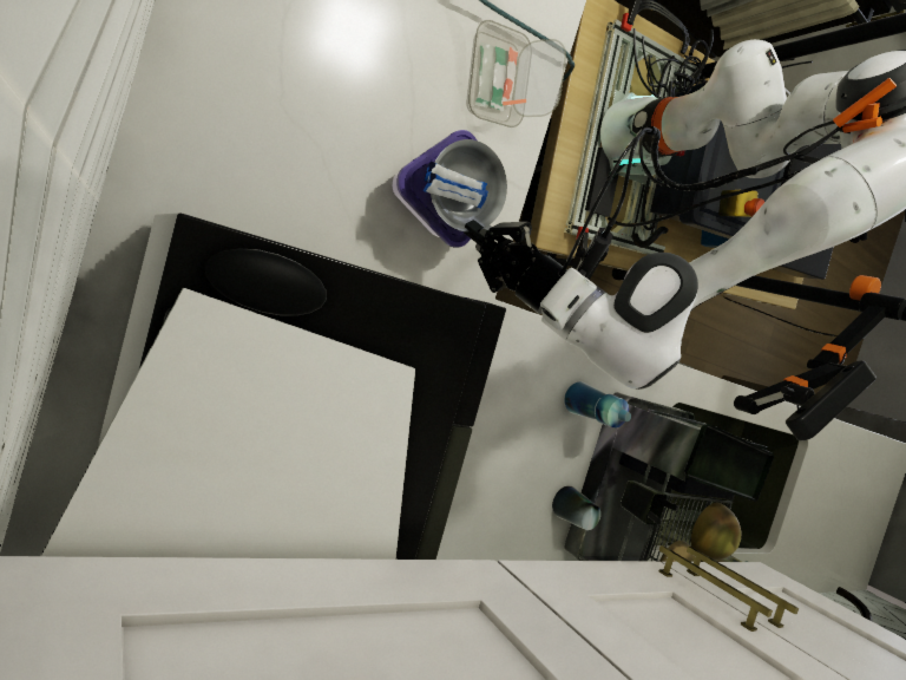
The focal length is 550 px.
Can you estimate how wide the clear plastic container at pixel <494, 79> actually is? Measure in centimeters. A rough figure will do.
About 15 centimetres.

